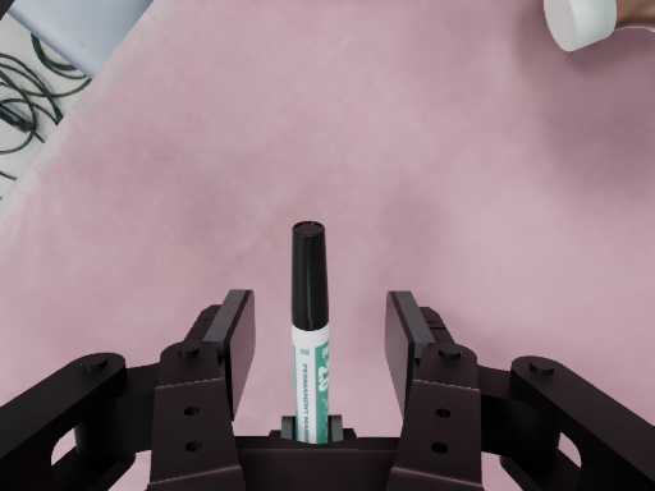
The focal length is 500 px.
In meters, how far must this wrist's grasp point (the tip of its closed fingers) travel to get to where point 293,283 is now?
0.048

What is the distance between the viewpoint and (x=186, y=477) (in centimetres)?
6.6

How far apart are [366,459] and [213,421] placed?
0.025 metres

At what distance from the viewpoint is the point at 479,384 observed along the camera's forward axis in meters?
0.110

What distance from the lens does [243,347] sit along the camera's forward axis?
0.454ft

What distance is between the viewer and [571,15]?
0.200 m

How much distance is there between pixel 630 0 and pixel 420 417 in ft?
0.646

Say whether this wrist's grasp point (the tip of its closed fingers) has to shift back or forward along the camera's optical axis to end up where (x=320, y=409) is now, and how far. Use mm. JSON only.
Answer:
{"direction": "forward", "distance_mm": 75}

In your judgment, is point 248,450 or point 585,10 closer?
point 248,450

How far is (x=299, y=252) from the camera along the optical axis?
0.190 metres

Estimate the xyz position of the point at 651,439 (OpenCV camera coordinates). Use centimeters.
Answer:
(5.5, 3.3, 8.5)

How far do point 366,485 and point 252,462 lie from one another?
0.72 inches

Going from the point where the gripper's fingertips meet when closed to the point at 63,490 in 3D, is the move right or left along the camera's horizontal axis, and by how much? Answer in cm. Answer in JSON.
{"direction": "left", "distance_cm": 4.9}

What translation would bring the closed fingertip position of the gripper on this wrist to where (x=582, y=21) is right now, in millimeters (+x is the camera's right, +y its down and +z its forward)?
(103, -113, 46)

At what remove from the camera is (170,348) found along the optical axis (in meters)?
0.114

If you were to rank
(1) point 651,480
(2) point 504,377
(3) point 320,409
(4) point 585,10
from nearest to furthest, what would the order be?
(1) point 651,480
(2) point 504,377
(4) point 585,10
(3) point 320,409

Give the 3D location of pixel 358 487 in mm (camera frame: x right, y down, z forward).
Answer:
(5, 36, 75)

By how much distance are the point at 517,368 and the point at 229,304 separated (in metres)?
0.076

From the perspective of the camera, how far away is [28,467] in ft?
0.277

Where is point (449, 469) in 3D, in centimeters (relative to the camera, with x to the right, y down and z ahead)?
(1.7, 3.1, 7.1)

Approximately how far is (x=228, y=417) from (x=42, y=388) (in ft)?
0.139

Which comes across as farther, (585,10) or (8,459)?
(585,10)

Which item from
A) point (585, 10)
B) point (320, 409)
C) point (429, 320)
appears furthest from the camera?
point (320, 409)

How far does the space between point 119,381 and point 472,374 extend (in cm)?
7.3

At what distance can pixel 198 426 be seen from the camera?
7.9 cm

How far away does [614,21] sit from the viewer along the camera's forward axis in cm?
20.0

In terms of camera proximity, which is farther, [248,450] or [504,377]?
[504,377]
